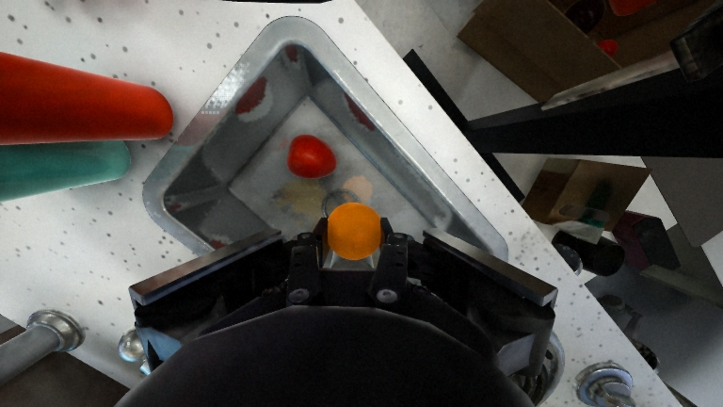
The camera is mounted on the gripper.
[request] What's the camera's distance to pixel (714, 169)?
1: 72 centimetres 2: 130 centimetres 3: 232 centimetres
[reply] 1
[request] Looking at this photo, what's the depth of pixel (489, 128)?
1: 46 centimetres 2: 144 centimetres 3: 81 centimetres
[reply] 1
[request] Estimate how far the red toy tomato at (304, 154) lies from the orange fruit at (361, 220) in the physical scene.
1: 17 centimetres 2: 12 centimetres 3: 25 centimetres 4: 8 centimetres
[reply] 4
